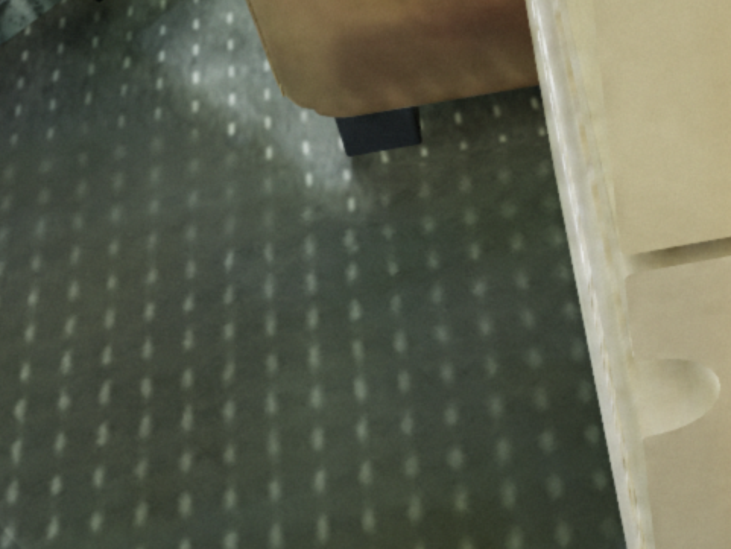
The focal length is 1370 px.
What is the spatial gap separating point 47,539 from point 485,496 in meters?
0.24

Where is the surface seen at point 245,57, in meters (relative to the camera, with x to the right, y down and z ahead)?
(-0.082, -0.150, 0.955)

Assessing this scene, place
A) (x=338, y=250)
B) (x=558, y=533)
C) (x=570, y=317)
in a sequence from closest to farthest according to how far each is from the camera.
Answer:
(x=558, y=533), (x=570, y=317), (x=338, y=250)

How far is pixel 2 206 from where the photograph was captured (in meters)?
0.92

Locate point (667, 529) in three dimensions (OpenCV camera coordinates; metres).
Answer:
(0.051, 0.043, 0.227)

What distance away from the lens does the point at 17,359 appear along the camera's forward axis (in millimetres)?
843

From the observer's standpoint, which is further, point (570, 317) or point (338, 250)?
point (338, 250)

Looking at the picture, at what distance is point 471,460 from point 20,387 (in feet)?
0.91

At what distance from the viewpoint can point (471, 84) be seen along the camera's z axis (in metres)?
0.80

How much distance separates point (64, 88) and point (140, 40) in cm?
6.3

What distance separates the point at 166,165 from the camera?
0.91m

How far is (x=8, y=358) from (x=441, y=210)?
275 millimetres

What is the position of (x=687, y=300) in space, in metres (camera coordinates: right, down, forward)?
(0.041, 0.003, 0.172)

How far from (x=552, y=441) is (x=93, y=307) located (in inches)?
11.82

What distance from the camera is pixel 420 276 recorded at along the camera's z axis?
81.5cm

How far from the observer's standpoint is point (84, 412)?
810 mm

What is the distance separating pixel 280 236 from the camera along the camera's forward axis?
855mm

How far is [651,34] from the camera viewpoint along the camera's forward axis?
13.4 centimetres

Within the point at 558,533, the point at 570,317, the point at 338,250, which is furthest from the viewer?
the point at 338,250

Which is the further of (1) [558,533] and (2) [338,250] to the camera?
(2) [338,250]

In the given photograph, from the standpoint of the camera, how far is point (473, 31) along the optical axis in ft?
2.50

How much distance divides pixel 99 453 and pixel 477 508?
0.22m
